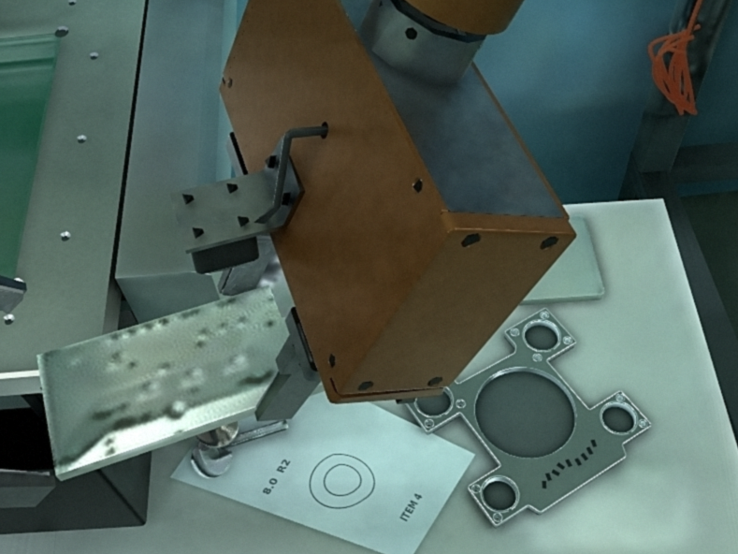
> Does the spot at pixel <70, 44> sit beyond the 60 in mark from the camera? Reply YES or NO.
NO
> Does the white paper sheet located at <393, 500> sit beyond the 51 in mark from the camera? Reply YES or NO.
NO
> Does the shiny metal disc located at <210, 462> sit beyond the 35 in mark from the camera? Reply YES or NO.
NO
